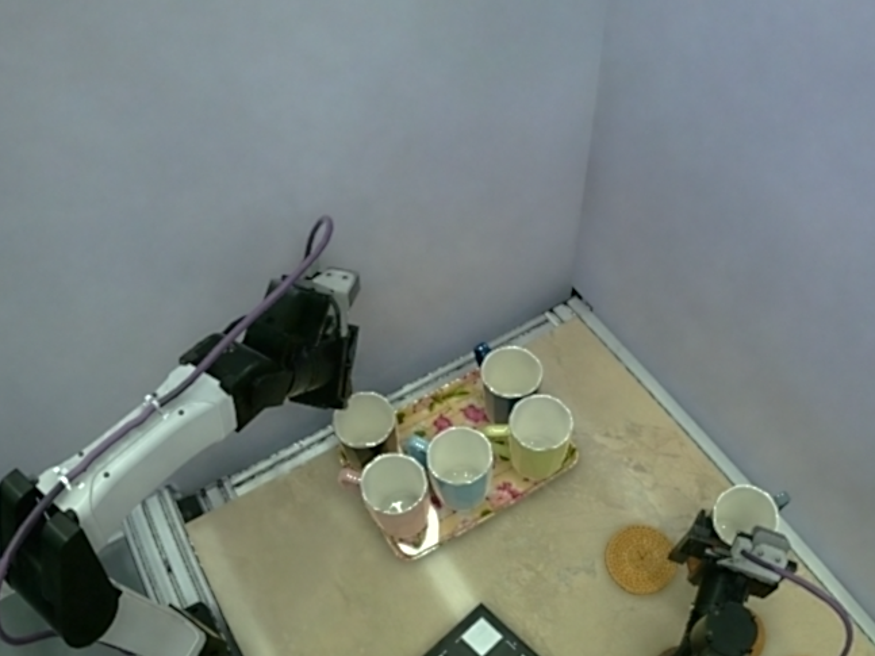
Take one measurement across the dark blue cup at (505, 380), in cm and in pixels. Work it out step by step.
Physical size: about 8.6 cm
Edges: (481, 386), (543, 372)
Apparent size = sqrt((543 - 481)^2 + (386 - 372)^2) = 64 px
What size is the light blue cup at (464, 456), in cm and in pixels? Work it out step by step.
Physical size: about 8.8 cm
Edges: (431, 480), (488, 440)
Apparent size = sqrt((488 - 431)^2 + (480 - 440)^2) = 70 px
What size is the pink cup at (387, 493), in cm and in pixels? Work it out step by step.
Physical size: about 8.6 cm
Edges: (369, 511), (419, 463)
Apparent size = sqrt((419 - 369)^2 + (511 - 463)^2) = 69 px
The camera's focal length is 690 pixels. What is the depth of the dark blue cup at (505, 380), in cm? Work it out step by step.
Distance = focal length * physical size / apparent size = 690 * 8.6 / 64 = 92.7 cm
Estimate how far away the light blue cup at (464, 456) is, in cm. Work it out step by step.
Distance = focal length * physical size / apparent size = 690 * 8.8 / 70 = 86.7 cm
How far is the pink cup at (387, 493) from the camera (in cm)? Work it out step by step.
Distance = focal length * physical size / apparent size = 690 * 8.6 / 69 = 86.0 cm
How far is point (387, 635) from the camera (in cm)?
81.3
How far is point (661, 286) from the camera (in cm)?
96.1
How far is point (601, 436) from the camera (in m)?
1.00
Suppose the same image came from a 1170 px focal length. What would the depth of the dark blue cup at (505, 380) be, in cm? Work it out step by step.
Distance = focal length * physical size / apparent size = 1170 * 8.6 / 64 = 157.2 cm
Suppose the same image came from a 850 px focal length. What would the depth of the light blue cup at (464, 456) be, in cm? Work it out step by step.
Distance = focal length * physical size / apparent size = 850 * 8.8 / 70 = 106.9 cm
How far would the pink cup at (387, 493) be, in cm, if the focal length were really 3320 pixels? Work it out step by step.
Distance = focal length * physical size / apparent size = 3320 * 8.6 / 69 = 413.8 cm
